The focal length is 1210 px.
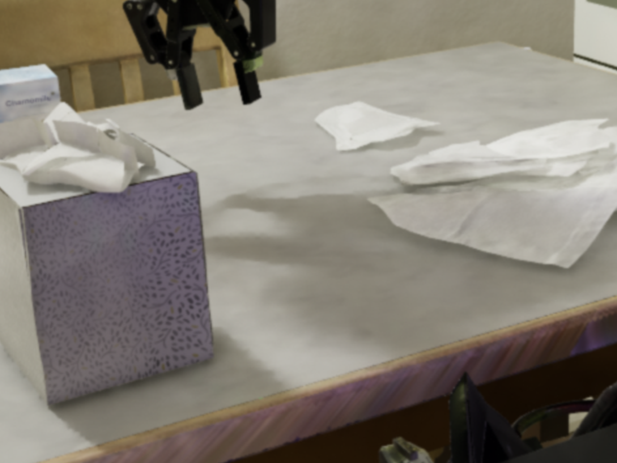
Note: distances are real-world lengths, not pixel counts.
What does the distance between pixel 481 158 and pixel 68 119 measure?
415 mm

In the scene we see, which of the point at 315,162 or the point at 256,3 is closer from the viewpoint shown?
the point at 256,3

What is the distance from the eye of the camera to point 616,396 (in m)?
0.72

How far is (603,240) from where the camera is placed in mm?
959

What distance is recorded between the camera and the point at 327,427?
76.3 cm

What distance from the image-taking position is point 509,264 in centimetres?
92.2

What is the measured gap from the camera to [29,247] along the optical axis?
71.6 cm

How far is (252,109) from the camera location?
1.39 meters

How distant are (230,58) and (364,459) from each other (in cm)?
78.7

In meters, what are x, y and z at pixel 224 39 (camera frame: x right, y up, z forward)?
(-0.071, 0.162, 1.022)

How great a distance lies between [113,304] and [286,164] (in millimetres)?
460

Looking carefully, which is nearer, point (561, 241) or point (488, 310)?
point (488, 310)

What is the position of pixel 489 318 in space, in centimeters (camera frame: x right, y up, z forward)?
(12.5, -6.0, 83.6)

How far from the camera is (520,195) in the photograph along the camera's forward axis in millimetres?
989

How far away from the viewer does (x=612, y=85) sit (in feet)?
4.60

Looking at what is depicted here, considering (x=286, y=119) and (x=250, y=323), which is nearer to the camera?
(x=250, y=323)

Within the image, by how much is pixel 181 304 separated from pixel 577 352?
0.28 m
